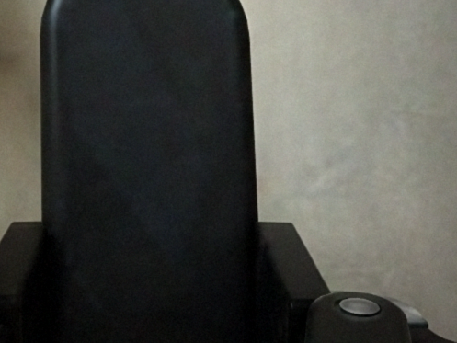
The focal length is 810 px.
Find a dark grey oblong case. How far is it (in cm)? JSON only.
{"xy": [154, 22], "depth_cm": 14.3}
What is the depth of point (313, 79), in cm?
28.3
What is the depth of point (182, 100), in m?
0.142
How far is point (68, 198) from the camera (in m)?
0.137
